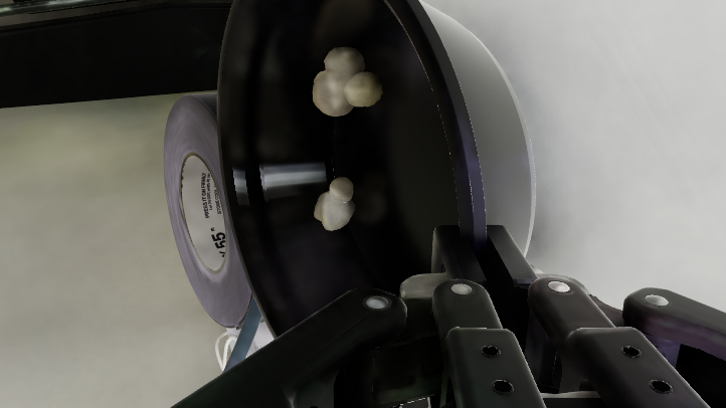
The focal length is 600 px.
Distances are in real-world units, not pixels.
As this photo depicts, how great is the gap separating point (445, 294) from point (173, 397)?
669mm

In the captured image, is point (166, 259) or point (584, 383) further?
point (166, 259)

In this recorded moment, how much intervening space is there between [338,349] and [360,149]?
187 mm

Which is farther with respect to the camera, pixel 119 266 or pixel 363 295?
pixel 119 266

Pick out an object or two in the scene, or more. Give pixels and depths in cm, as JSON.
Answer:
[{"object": "popcorn", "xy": [349, 75], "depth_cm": 26.1}]

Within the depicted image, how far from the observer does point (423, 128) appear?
24.3cm

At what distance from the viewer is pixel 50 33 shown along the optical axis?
51.32 inches

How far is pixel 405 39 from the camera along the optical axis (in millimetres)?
242

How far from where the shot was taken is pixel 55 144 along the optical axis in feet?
3.97

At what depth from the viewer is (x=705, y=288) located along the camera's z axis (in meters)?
0.18

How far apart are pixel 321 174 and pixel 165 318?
59.7 cm

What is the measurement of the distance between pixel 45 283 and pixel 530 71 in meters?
0.83

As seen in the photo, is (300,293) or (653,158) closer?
(653,158)

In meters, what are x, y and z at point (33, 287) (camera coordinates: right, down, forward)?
(-0.456, 0.116, 0.842)

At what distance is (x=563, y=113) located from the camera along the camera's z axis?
20.9cm

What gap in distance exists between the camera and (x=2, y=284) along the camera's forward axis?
2.751 ft

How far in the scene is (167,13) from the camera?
142.5cm

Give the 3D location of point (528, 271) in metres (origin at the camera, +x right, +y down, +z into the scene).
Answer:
(0.038, 0.016, 0.140)
